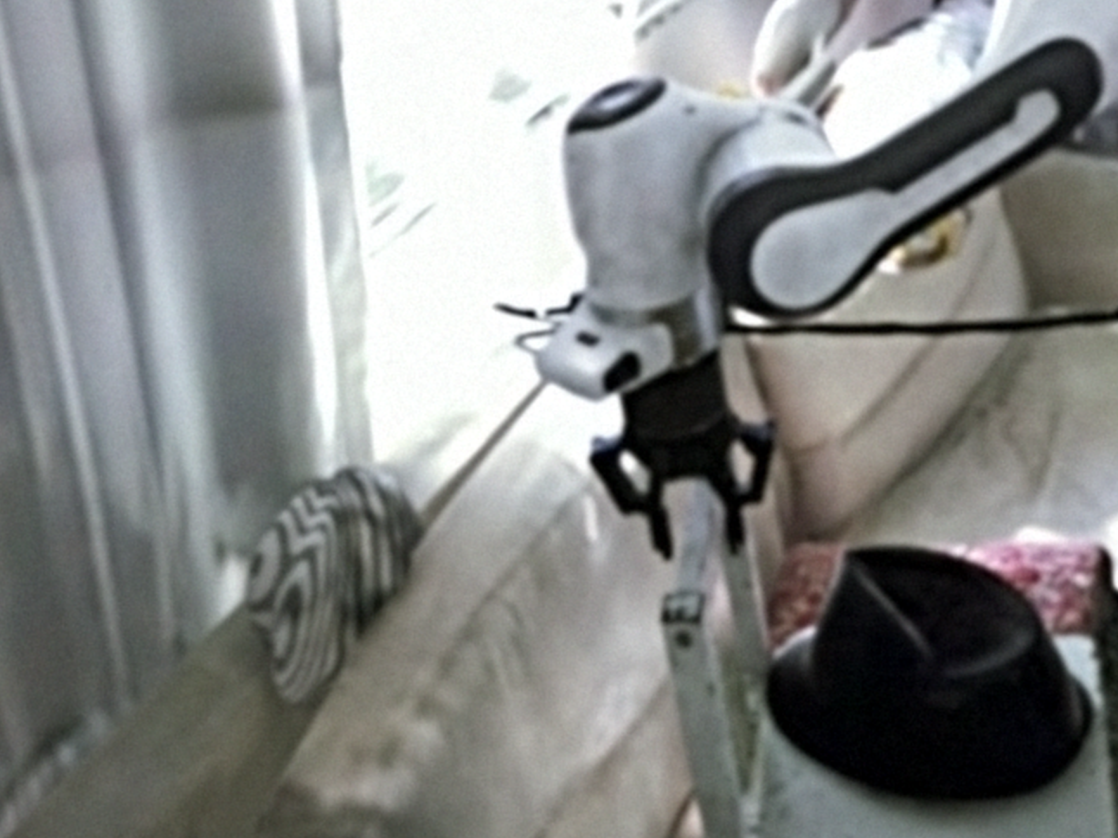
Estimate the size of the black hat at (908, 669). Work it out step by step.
Real span: about 22.9 cm
Endpoints: (819, 613), (1071, 771)
Span in pixels = sqrt((1071 - 819)^2 + (771 - 613)^2) = 297 px
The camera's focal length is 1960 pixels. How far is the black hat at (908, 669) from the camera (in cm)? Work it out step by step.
Distance = focal length * real span / span in pixels = 1960 * 22.9 / 297 = 151.1 cm
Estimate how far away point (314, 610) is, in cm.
158.1
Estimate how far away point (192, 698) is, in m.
1.60
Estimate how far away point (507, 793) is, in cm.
161.2
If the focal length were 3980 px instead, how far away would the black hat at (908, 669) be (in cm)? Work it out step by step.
Distance = focal length * real span / span in pixels = 3980 * 22.9 / 297 = 306.9 cm
